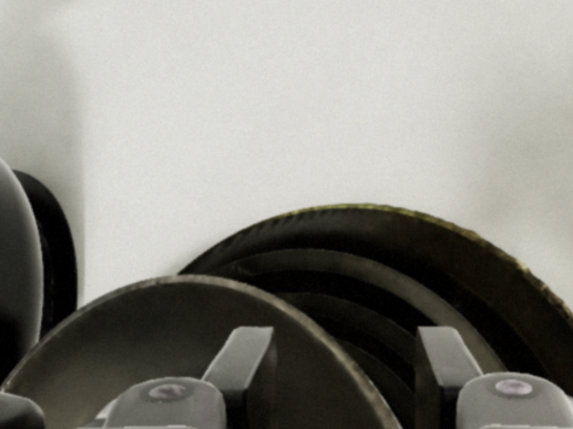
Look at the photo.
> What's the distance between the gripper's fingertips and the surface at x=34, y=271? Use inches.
9.0
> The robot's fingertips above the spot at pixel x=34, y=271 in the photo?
no
